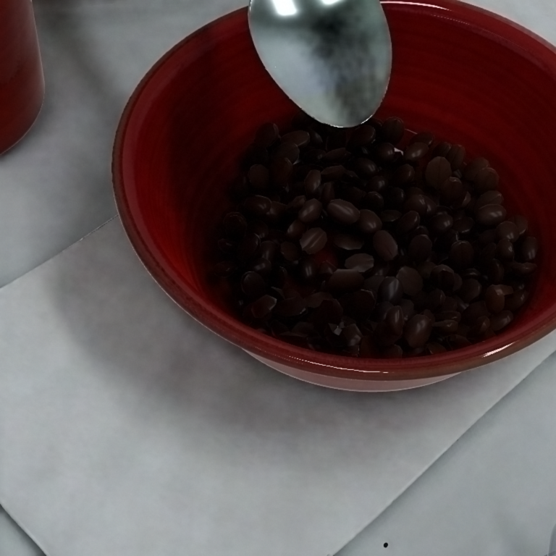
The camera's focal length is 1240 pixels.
Straight-line distance, the surface at (x=244, y=269) to the surface at (x=407, y=423) in inches? -> 3.0 inches
Under 37 inches from the camera, the surface at (x=407, y=423)? Return a boolean. -> true
Estimate how far from the lens the surface at (x=452, y=551) is. Answer in inches. -> 14.9 inches
Roughly how far is the surface at (x=452, y=551) from the surface at (x=182, y=300) in the actual scene in inches? -> 4.5 inches
Find the distance between the surface at (x=182, y=300) and the camera. Answer in inches. -> 14.1 inches
Is the surface at (x=329, y=130) more distant from the camera than 9.8 inches? Return a boolean. -> true
What's the as-the-crow-flies distance from the surface at (x=181, y=545) to the surface at (x=302, y=146) in inches? -> 6.0 inches
Quick one: depth of the surface at (x=302, y=146) in inches? -> 17.6 inches
